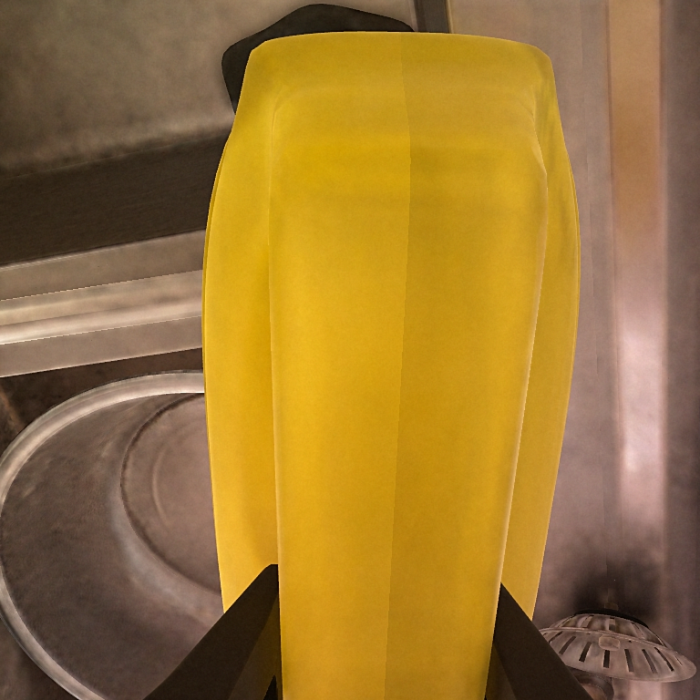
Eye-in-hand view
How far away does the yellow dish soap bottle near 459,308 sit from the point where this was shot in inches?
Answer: It's roughly 2.3 inches from the lens.
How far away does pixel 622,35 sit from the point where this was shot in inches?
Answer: It's roughly 10.1 inches from the lens.
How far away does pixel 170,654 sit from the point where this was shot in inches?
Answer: It's roughly 25.9 inches from the lens.
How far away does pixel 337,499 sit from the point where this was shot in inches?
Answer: It's roughly 2.6 inches from the lens.
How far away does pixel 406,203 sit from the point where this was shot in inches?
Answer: It's roughly 2.2 inches from the lens.
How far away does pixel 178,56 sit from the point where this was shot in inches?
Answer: It's roughly 18.7 inches from the lens.
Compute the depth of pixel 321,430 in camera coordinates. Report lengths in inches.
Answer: Estimated at 2.5 inches.
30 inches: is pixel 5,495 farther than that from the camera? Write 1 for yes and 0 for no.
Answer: 0
